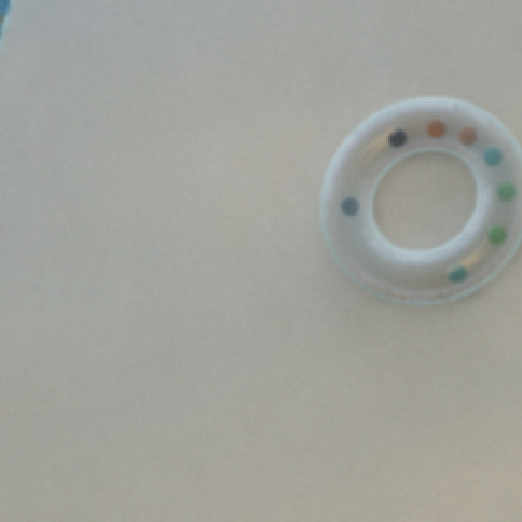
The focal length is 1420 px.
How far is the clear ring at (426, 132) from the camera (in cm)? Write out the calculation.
Real size: about 8.2 cm
Edges: (349, 277), (502, 125)
Apparent size = sqrt((502 - 349)^2 + (277 - 125)^2) = 216 px
Distance = focal length * real size / apparent size = 1420 * 8.2 / 216 = 53.9 cm
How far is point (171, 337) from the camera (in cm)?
59.1
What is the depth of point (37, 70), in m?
0.640
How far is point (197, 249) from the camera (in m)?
0.595
